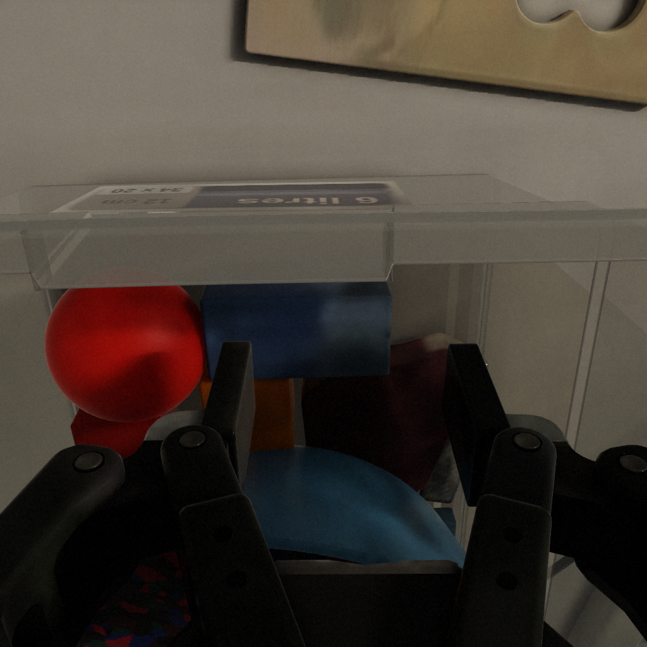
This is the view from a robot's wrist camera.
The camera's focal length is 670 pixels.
In the left-right direction, how far is the point at (483, 152) from the fingers, in cm?
Answer:
4.4 right
how far left or right do the fingers have to go to be in line with the point at (598, 43)
I need it in cm.
Answer:
7.3 right
Find: distance between gripper tips and the point at (30, 63). I need it in cm. Digits only.
Answer:
13.0
Is the point at (598, 43) higher or lower than the gripper's aim point in the wrist camera, and by what distance, in cm?
Answer:
7.4 up
How much higher or lower than the tool line is the point at (483, 152), as seen by the wrist camera, in cm?
Answer:
4.1 up
Along the direction of approach, how far does the point at (483, 152) lie ahead of the tips, in cm? Digits only.
Answer:
6.4
